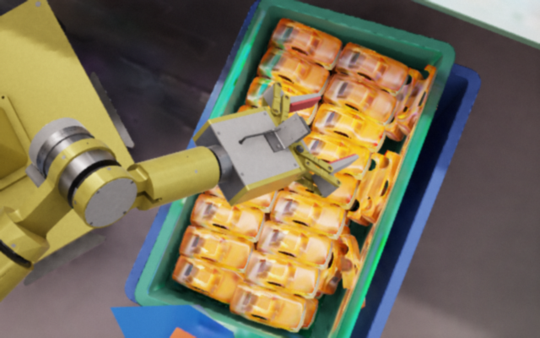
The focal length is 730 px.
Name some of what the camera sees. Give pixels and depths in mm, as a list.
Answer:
- orange toy car shell [297,67]: 1264 mm

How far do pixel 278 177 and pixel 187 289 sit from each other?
53.4 cm

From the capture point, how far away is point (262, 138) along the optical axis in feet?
2.714

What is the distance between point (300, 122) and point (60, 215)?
282 millimetres

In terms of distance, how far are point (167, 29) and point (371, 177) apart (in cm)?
80.3

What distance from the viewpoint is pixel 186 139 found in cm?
174.5

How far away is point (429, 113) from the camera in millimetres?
1194

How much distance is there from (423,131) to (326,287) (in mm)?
305

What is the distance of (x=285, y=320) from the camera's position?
118.0 centimetres

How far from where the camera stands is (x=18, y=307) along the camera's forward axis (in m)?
1.703

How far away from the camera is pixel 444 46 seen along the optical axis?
121.4cm

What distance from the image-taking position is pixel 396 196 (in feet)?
3.845

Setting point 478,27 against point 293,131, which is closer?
point 293,131

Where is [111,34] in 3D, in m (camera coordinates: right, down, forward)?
(-0.394, -0.335, 1.811)

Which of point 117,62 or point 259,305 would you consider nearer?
point 259,305

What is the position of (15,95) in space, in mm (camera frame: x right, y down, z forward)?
(-523, -150, 1494)

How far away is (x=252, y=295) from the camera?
1193mm
